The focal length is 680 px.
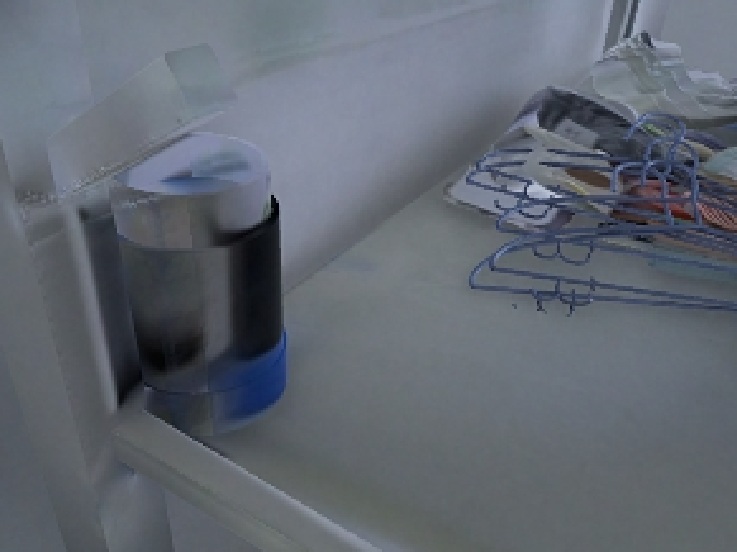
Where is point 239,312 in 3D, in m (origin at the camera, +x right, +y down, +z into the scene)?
(-0.077, 0.022, 0.429)

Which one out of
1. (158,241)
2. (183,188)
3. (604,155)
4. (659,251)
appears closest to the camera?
(158,241)

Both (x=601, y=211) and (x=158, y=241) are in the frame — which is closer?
(x=158, y=241)

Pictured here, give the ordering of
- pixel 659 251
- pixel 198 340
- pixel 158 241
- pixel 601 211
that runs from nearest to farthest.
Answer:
pixel 158 241, pixel 198 340, pixel 659 251, pixel 601 211

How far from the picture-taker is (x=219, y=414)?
1.511 feet

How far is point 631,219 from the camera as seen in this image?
0.738 meters

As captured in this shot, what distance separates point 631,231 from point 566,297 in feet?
0.414

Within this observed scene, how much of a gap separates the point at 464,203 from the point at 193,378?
1.304 ft

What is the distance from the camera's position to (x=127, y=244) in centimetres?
40.0

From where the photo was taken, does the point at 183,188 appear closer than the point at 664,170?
Yes

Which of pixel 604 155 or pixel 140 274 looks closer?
pixel 140 274

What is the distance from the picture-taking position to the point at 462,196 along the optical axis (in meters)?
0.757

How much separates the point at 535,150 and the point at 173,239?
51.6 cm

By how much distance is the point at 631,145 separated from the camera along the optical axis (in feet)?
2.744

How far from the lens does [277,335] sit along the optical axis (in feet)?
1.549

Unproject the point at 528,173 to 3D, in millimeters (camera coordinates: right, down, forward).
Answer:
(181, -116, 756)

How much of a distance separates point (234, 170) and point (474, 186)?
1.252ft

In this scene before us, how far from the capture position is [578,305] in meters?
0.598

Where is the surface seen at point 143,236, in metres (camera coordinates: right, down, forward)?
(-0.124, -0.022, 0.397)

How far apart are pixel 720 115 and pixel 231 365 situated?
2.908 feet

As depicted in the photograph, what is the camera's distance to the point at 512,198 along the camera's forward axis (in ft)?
2.489

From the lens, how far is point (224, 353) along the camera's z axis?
0.438 metres

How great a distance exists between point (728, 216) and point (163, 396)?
62.4 cm
